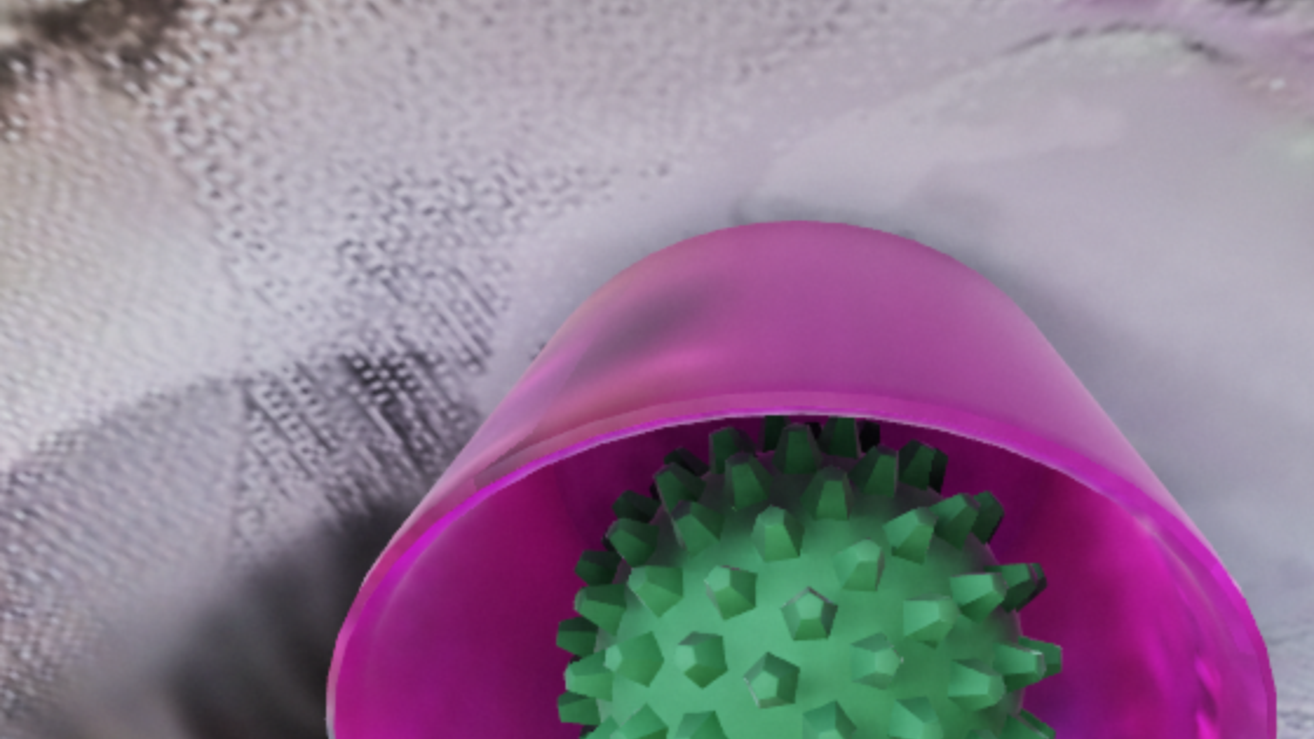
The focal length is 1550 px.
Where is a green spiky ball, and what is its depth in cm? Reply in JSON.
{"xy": [791, 704], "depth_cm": 9.7}
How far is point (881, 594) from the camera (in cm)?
9.9
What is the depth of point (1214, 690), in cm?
9.9
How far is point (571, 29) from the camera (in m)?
0.10
